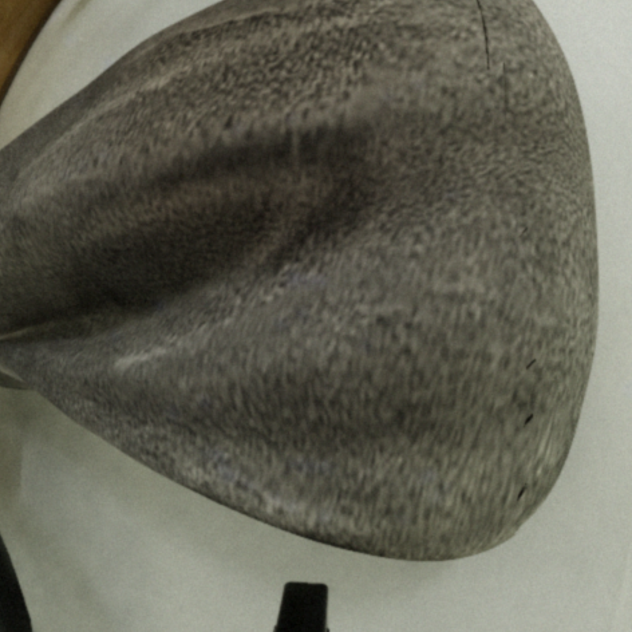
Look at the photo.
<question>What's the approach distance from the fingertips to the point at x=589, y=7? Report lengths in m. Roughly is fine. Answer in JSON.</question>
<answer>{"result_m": 0.04}</answer>
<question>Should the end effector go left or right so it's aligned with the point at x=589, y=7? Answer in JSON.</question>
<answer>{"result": "right"}</answer>
